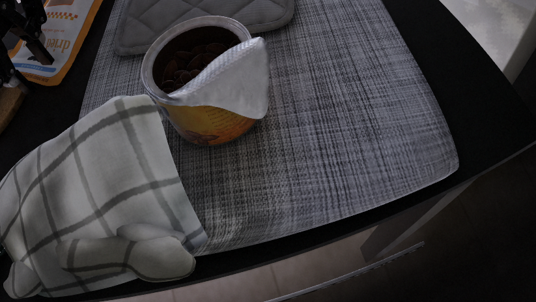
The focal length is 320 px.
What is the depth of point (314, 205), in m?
0.217
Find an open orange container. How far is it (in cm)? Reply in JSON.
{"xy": [237, 97], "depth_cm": 20.5}
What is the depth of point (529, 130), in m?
0.215
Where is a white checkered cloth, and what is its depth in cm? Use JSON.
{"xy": [129, 216], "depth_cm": 18.3}
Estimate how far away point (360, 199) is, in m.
0.210
